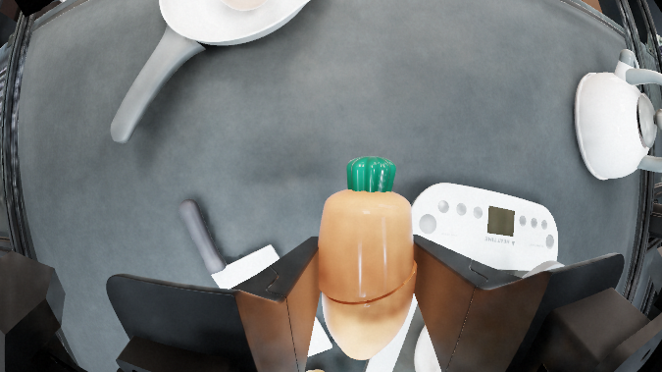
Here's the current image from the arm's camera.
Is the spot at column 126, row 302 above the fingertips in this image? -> No.
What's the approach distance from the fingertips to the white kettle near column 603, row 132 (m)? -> The along-axis distance from the fingertips to the white kettle near column 603, row 132 works out to 0.080 meters.
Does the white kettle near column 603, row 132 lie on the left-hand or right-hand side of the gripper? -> To grasp the white kettle near column 603, row 132, the jaws have to slide right.
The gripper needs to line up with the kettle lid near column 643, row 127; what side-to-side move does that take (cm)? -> Relative to the jaws, the side-to-side position of the kettle lid near column 643, row 127 is 28.2 centimeters right.
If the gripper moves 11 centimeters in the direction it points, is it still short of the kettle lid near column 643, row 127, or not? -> no
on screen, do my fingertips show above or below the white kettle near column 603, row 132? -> In the 2D image, the fingertips are below the white kettle near column 603, row 132.
